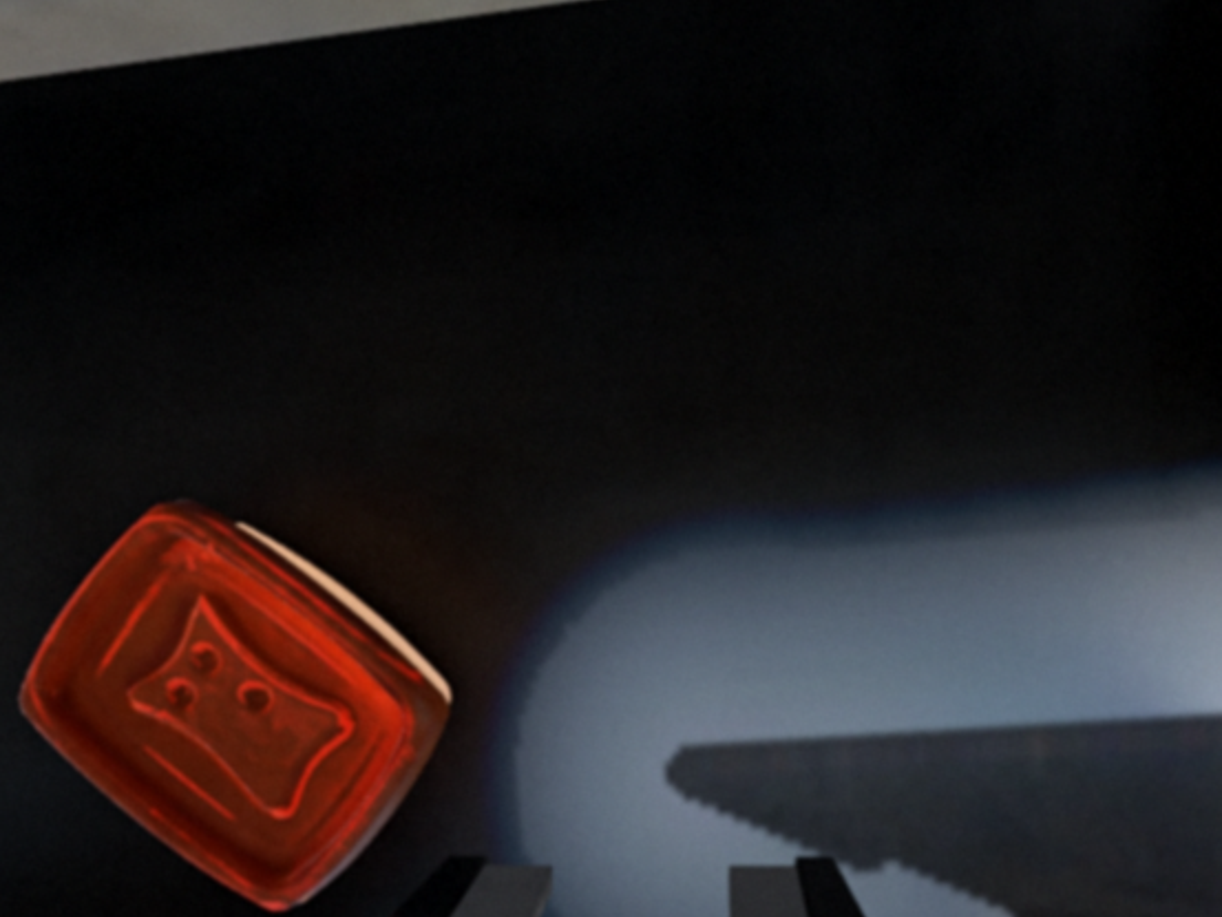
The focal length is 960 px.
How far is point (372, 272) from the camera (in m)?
0.30
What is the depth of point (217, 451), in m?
0.31
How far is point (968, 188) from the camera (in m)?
0.28
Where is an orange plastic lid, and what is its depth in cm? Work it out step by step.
Location: (253, 754)
Opposite edges: (81, 584), (382, 824)
Span in the image = sqrt((382 - 81)**2 + (824 - 584)**2) = 385 px
Actual span ~ 11.0 cm
Depth = focal length * actual span / span in the image = 960 * 11.0 / 385 = 27.4 cm
